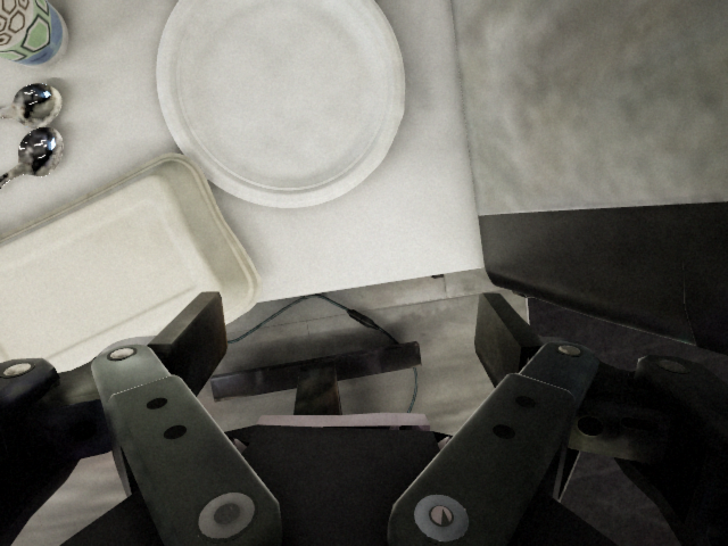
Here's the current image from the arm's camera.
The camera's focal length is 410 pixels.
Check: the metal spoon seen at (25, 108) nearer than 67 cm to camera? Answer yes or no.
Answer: Yes
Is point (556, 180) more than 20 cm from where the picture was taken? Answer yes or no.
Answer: Yes
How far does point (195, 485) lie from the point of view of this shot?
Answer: 5.1 cm
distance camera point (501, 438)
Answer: 5.9 cm
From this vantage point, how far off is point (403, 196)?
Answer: 42.3 cm
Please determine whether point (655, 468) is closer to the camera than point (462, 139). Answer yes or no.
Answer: Yes
